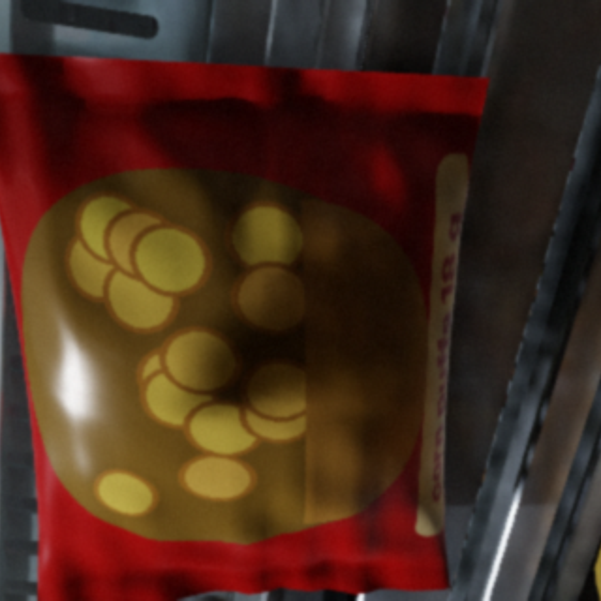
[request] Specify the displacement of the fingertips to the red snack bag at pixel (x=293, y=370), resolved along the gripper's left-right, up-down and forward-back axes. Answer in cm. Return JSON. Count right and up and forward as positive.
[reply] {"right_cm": 0.6, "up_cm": 1.6, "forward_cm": 1.9}
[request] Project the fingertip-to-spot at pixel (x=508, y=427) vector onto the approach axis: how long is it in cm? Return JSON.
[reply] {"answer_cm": 5.7}
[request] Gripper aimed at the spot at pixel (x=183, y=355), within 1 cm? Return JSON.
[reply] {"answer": false}
